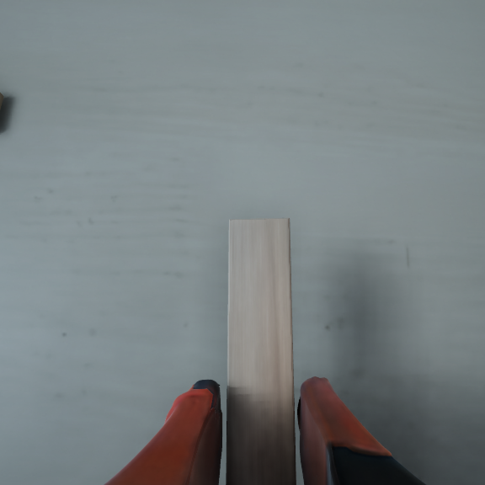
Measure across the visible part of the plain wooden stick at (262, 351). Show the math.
True size ≈ 1.7 cm
Opposite edges: (227, 351), (293, 351)
Apparent size = 293 - 227 = 66 px
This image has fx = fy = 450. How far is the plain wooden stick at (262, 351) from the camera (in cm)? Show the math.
Distance from the camera = focal length * true size / apparent size = 450 * 1.7 / 66 = 11.6 cm
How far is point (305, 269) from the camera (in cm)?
17.5
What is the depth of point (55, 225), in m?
0.179
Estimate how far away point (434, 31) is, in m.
0.203
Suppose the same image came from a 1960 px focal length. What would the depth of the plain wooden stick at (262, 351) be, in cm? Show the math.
Distance from the camera = focal length * true size / apparent size = 1960 * 1.7 / 66 = 50.5 cm
